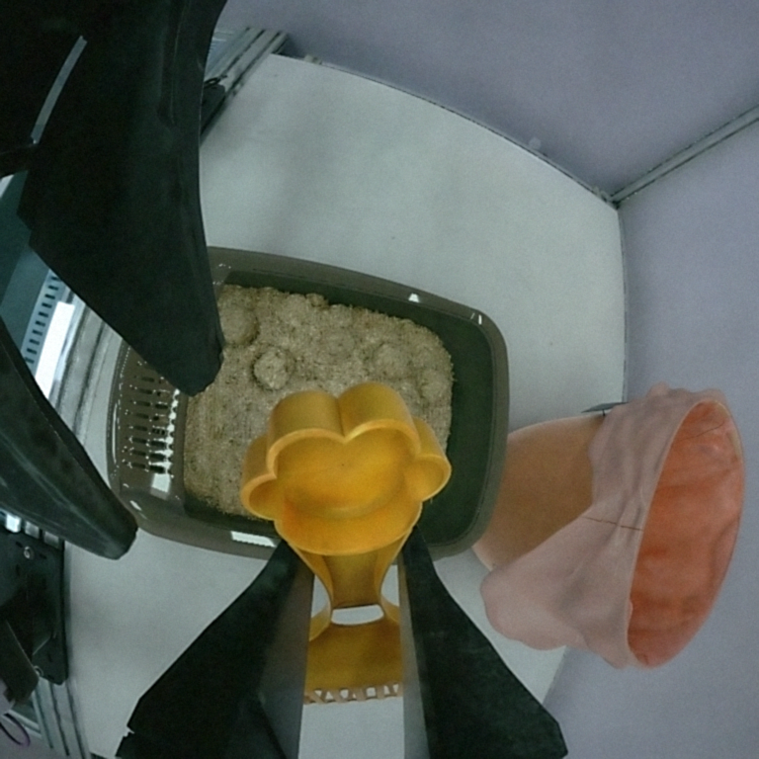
* **move to the pink container at x=581, y=588 in tool frame:** 14 centimetres to the right, 10 centimetres down, 6 centimetres forward
